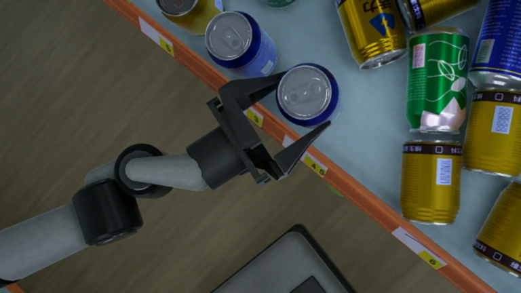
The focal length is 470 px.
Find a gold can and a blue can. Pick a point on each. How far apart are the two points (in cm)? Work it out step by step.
Gold can: at (370, 30), depth ≈ 53.0 cm
Blue can: at (305, 87), depth ≈ 47.1 cm
Difference in the image plane ≈ 10.6 cm
Depth difference = 53.0 - 47.1 = 5.9 cm
Total distance = sqrt(difference in the image plane^2 + depth difference^2) = sqrt(10.6^2 + 5.9^2) = 12.1 cm
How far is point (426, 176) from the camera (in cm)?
51.1
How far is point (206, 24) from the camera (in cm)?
60.1
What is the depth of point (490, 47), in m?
0.51
